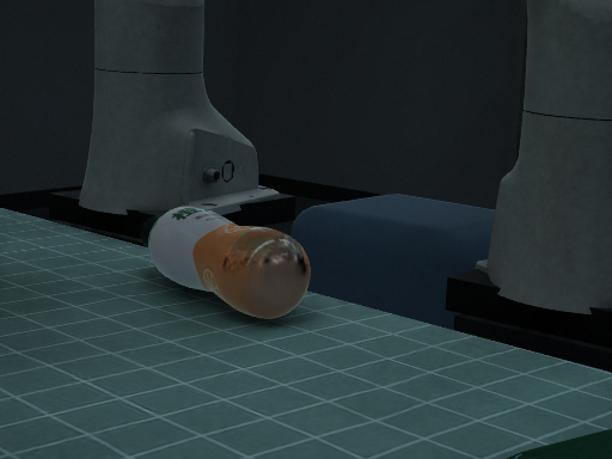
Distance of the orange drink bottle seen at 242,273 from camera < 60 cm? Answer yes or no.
no
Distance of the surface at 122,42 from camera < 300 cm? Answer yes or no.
yes
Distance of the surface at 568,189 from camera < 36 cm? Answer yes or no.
no
